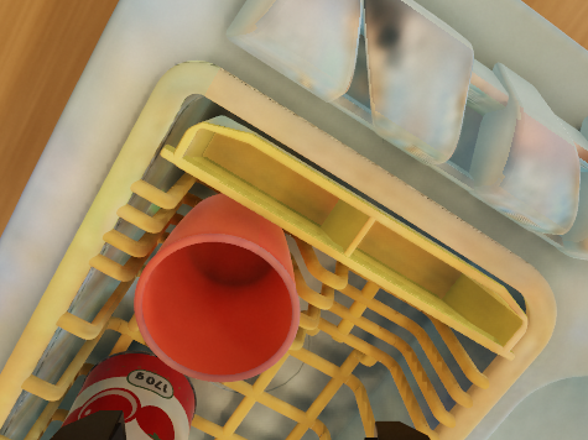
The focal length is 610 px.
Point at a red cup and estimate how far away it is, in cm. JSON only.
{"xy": [227, 288], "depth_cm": 20.9}
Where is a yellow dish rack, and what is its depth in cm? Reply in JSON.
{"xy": [264, 178], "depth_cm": 20.2}
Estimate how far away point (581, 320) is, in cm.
18.5
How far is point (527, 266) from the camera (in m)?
0.173
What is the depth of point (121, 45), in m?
0.154
